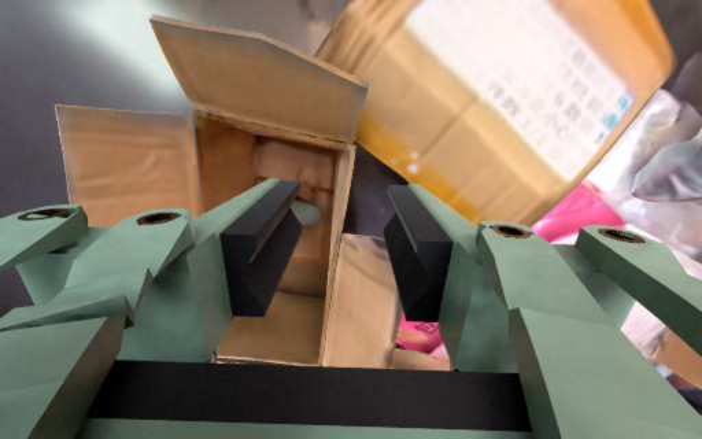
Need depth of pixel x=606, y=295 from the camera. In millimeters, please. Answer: 44
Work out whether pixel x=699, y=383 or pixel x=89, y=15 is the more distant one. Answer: pixel x=699, y=383
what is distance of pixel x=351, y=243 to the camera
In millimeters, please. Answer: 163
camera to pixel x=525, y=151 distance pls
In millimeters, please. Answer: 142
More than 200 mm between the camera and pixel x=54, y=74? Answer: yes
